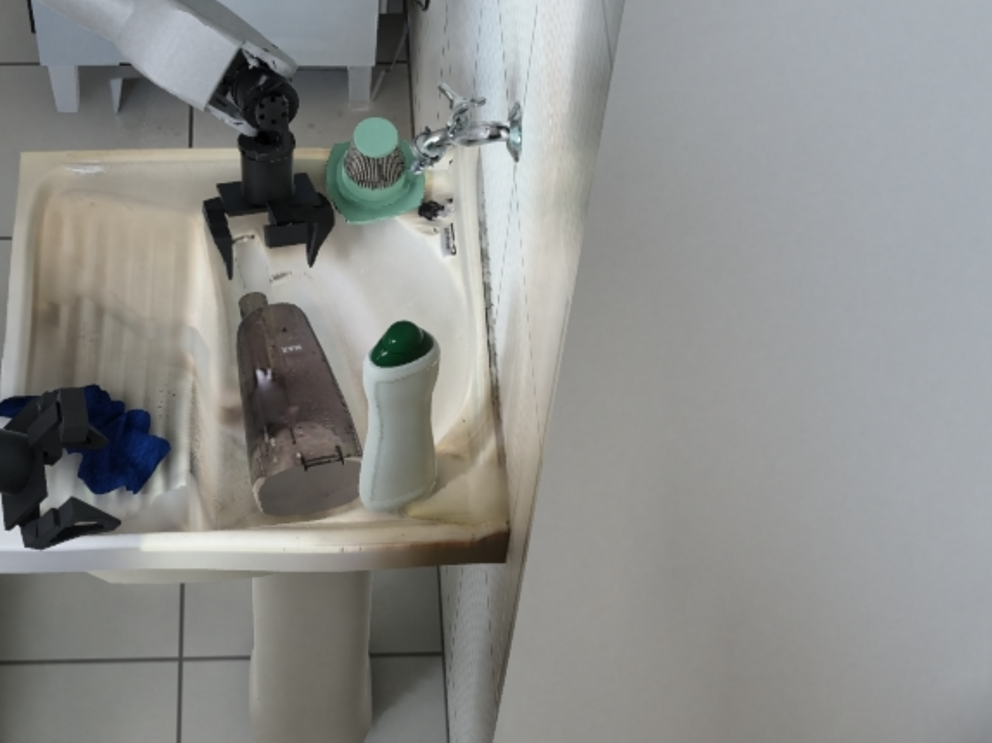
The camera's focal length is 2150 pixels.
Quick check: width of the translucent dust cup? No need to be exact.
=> 0.1 m
